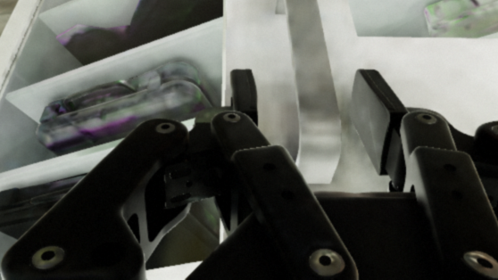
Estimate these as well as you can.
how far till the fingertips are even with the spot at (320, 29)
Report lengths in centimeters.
1.4 centimeters
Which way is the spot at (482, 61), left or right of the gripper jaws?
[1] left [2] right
[2] right
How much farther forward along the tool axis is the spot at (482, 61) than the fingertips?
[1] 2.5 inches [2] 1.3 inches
[2] 1.3 inches
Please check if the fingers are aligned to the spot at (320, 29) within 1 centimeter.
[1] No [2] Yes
[1] No
